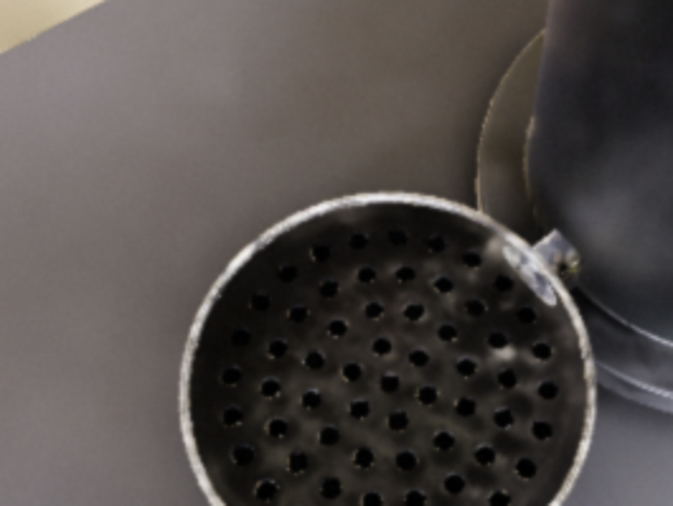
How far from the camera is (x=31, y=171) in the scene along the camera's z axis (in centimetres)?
31.3

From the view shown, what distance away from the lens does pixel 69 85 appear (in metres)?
0.323

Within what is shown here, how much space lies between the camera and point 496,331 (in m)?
0.248

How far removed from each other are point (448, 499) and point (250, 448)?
45 mm

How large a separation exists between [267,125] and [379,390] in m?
0.099

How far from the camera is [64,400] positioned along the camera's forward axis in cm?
28.6

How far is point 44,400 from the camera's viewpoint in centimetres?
28.6

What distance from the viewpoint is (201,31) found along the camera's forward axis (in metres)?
0.327

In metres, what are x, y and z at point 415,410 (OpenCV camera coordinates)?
(0.017, 0.034, 0.241)

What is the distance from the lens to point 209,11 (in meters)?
0.330

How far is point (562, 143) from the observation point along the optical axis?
0.236m

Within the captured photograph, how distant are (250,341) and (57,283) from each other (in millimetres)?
72

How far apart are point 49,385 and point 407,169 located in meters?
0.106

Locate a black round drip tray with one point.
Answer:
(460,364)

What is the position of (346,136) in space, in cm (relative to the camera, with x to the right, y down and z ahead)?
(0.3, -3.2, 31.0)
